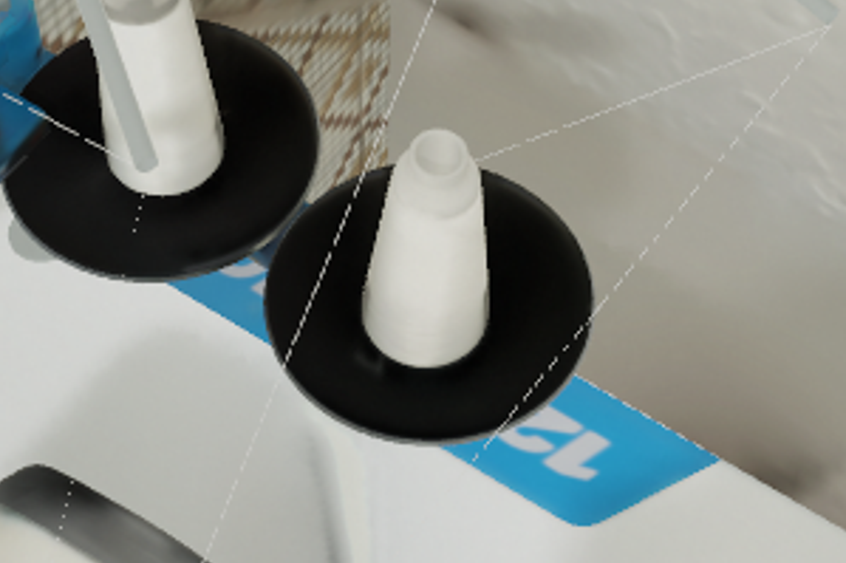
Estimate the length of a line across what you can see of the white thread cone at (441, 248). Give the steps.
Real size ≈ 4.2 cm
Endpoints: (373, 248), (485, 248)
Apparent size = 485 - 373 = 112 px
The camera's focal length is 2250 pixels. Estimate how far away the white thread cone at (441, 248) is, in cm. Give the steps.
Distance from the camera = focal length × real size / apparent size = 2250 × 4.2 / 112 = 84.4 cm
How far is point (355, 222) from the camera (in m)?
0.918
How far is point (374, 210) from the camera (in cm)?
92.3
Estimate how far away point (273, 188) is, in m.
0.925
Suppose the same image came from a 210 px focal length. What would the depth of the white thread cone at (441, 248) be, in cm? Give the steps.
Distance from the camera = focal length × real size / apparent size = 210 × 4.2 / 112 = 7.9 cm
